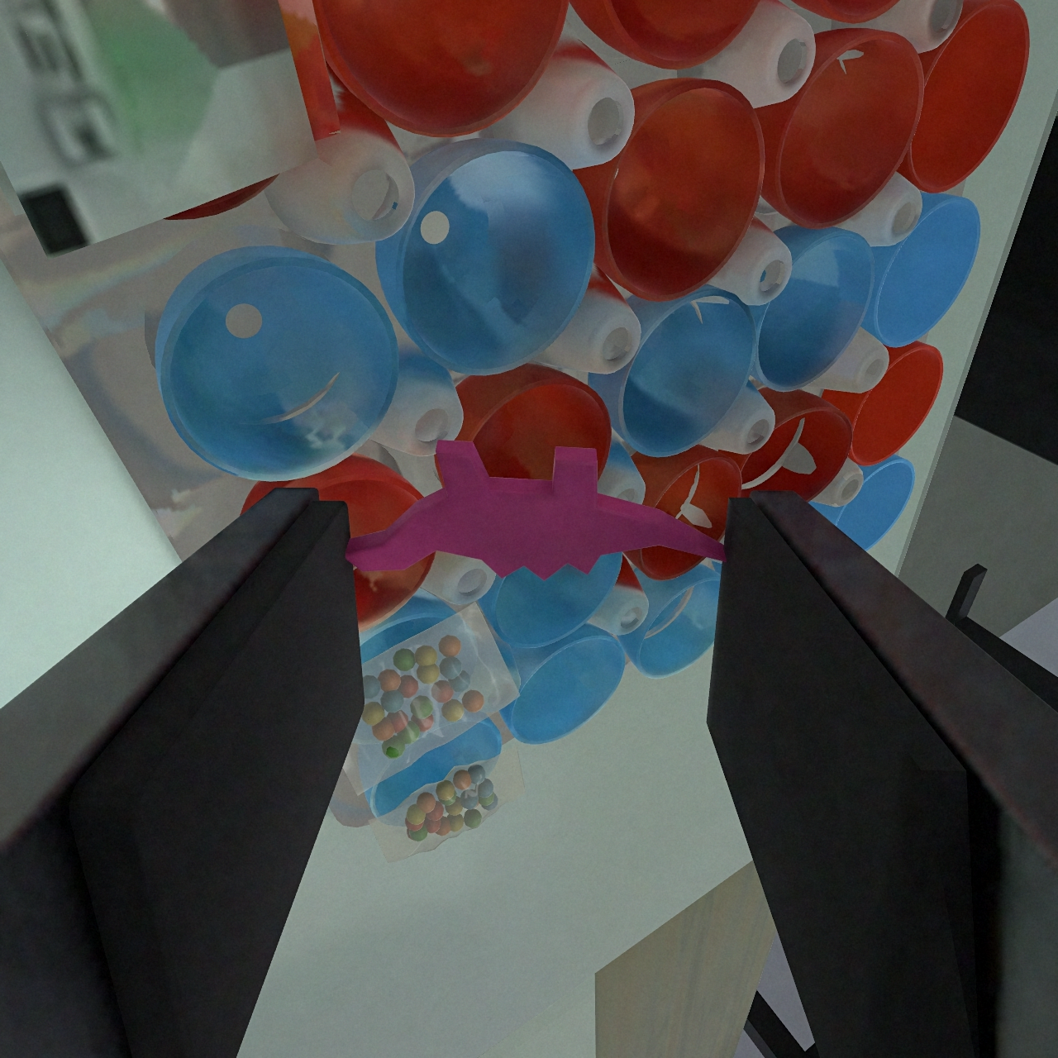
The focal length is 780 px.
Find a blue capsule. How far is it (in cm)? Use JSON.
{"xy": [302, 333], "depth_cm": 11.2}
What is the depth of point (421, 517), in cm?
6.8
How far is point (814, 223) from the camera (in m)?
0.132
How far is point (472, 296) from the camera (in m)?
0.121
